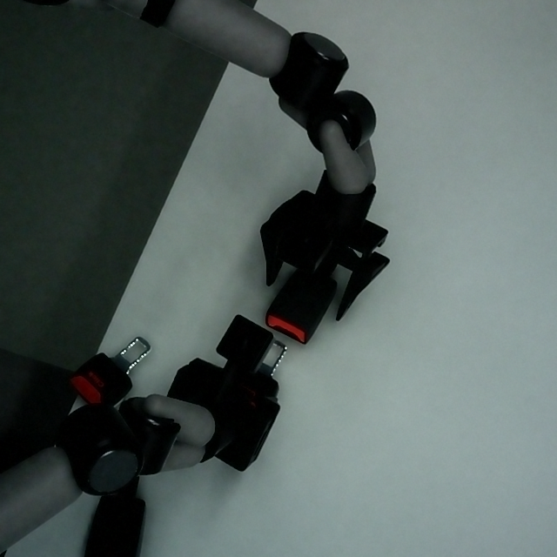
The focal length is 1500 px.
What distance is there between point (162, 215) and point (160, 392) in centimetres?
20.6

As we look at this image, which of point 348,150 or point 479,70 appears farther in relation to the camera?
point 479,70

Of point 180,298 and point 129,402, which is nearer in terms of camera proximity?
point 129,402

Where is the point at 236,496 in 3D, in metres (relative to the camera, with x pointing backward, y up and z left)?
(-1.503, -0.219, 0.042)

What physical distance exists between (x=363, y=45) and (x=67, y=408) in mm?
717

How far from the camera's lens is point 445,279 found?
1597 mm

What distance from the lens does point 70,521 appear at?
1.495 m

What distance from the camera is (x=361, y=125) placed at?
57.52 inches

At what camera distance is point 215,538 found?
148.5 centimetres

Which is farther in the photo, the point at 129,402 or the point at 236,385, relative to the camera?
the point at 236,385

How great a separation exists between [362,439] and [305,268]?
0.201m

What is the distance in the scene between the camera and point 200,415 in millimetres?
1373

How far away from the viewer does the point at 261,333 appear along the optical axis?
1.400m

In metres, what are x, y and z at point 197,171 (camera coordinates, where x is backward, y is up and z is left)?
(-1.657, 0.118, 0.090)

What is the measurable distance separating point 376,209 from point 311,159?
0.094 meters

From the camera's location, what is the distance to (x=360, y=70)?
67.24 inches

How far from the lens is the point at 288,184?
1648 mm
